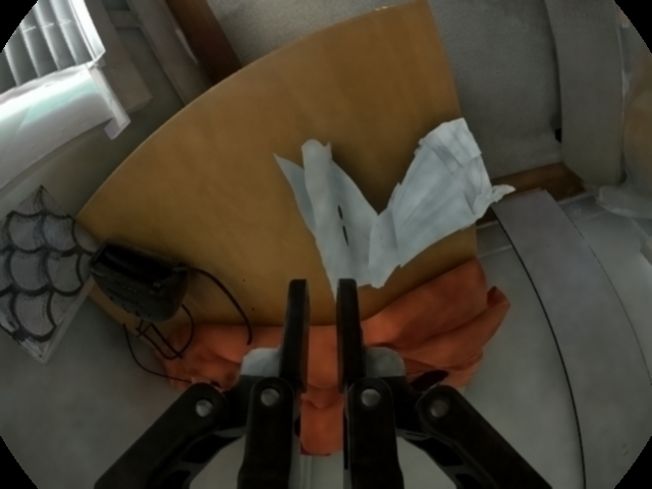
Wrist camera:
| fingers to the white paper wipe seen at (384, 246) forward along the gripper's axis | 4.5 cm |
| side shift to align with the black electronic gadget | 14.1 cm left |
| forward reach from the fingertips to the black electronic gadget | 5.2 cm |
